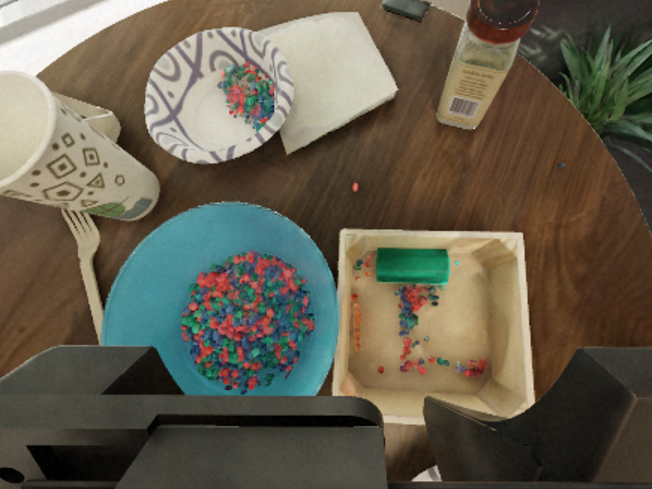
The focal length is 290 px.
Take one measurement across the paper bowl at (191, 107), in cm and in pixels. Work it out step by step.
Real span ≈ 14.6 cm
Opposite edges: (148, 130), (285, 61)
Span in the image = √((285 - 148)² + (130 - 61)²) = 153 px
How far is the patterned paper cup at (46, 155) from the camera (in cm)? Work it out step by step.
Real span ≈ 7.6 cm
Opposite edges: (38, 202), (57, 99)
Span in the image = √((57 - 38)² + (202 - 99)²) = 105 px
Distance from the camera = focal length · real span / span in the image = 290 · 7.6 / 105 = 21.0 cm
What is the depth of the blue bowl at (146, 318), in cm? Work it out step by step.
Real span ≈ 17.4 cm
Opposite edges: (106, 299), (338, 299)
Span in the image = 338 - 106 = 232 px
Distance from the camera = focal length · real span / span in the image = 290 · 17.4 / 232 = 21.8 cm
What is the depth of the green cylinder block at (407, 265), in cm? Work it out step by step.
Real span ≈ 5.9 cm
Opposite edges: (376, 264), (449, 267)
Span in the image = √((449 - 376)² + (267 - 264)²) = 73 px
Distance from the camera = focal length · real span / span in the image = 290 · 5.9 / 73 = 23.4 cm
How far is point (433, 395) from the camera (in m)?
0.235
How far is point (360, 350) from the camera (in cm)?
25.2
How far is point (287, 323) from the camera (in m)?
0.256
